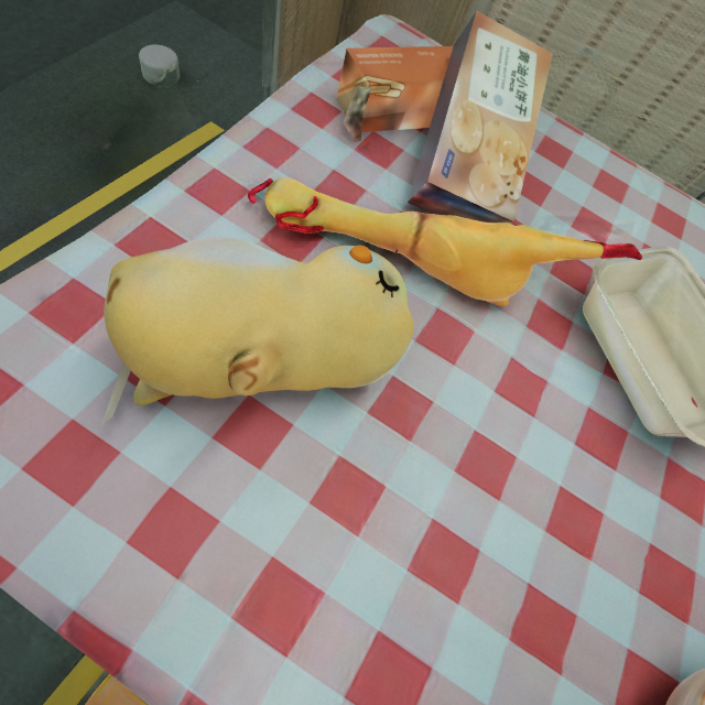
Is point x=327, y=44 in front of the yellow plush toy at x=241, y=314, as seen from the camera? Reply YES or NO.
NO
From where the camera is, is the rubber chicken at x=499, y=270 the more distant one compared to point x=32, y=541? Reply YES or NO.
YES
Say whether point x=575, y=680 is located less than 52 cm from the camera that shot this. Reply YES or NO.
YES
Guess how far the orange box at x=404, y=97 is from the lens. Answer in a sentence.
Measured from the camera, the orange box at x=404, y=97 is 46.7 cm away.
